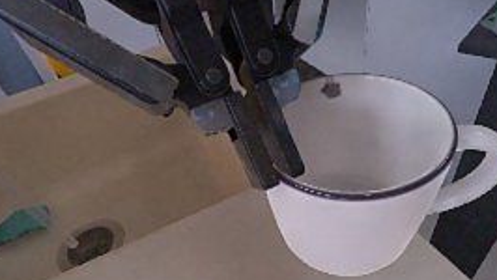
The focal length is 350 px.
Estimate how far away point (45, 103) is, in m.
0.527
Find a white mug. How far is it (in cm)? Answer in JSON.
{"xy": [344, 210], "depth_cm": 12.3}
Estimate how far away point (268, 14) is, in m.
0.819
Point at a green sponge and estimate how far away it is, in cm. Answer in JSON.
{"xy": [21, 224], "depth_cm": 53.3}
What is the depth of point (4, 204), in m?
0.572
